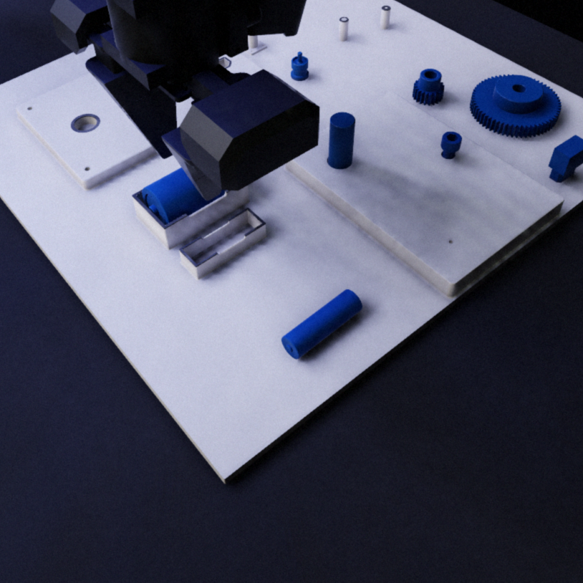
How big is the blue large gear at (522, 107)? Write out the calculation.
Real size ≈ 6.2 cm
Edge pixels: (472, 95), (558, 116)
Size in the image = √((558 − 472)² + (116 − 95)²) = 89 px
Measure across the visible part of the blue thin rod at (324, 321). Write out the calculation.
Real size ≈ 5.1 cm
Edge pixels: (286, 350), (358, 297)
Size in the image = √((358 − 286)² + (350 − 297)²) = 89 px
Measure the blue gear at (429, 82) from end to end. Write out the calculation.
Real size ≈ 2.6 cm
Edge pixels: (426, 103), (432, 68)
Size in the image = √((432 − 426)² + (103 − 68)²) = 36 px
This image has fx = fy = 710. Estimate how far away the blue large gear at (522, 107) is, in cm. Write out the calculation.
Depth = focal length × real size ÷ size in the image = 710 × 6.2 ÷ 89 = 49.5 cm
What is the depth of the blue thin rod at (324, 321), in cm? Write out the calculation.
Depth = focal length × real size ÷ size in the image = 710 × 5.1 ÷ 89 = 40.7 cm
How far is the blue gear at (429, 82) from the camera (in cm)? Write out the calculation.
Depth = focal length × real size ÷ size in the image = 710 × 2.6 ÷ 36 = 51.3 cm
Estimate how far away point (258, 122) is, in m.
0.33
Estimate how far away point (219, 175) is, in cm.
33.7
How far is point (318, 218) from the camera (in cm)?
46.6
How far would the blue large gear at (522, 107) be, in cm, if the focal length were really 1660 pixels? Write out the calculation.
Depth = focal length × real size ÷ size in the image = 1660 × 6.2 ÷ 89 = 115.6 cm
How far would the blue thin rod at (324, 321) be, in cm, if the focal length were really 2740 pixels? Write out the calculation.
Depth = focal length × real size ÷ size in the image = 2740 × 5.1 ÷ 89 = 157.0 cm
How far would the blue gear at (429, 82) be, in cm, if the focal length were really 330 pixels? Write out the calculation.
Depth = focal length × real size ÷ size in the image = 330 × 2.6 ÷ 36 = 23.8 cm
